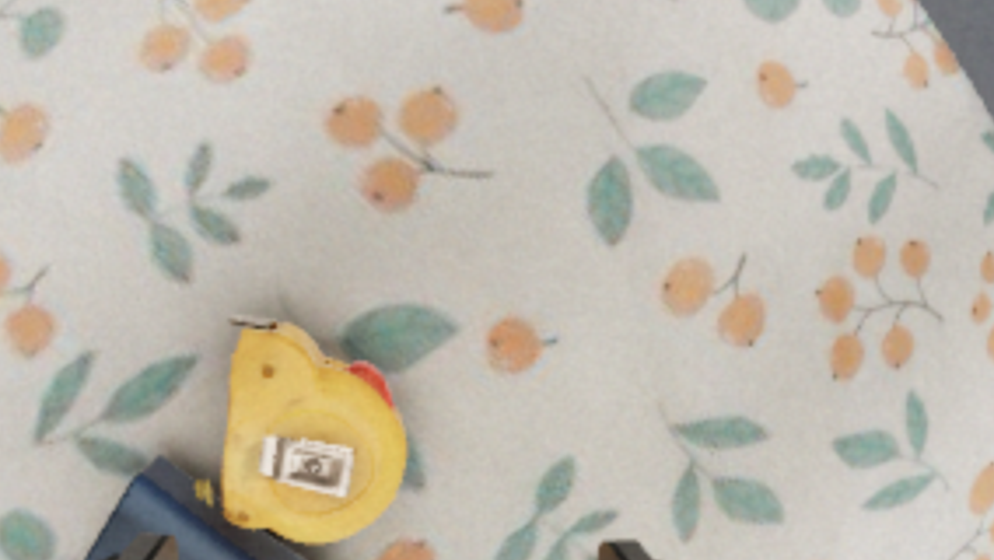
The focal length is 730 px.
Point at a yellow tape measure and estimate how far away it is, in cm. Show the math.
Pixel: (278, 474)
Edge pixels: (310, 542), (318, 350)
Size in pixels = √((318 − 310)² + (542 − 350)²) = 192 px
Real size ≈ 6.9 cm
Depth = focal length × real size ÷ size in pixels = 730 × 6.9 ÷ 192 = 26.2 cm
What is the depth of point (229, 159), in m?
0.27
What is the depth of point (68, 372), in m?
0.28
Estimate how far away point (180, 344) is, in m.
0.28
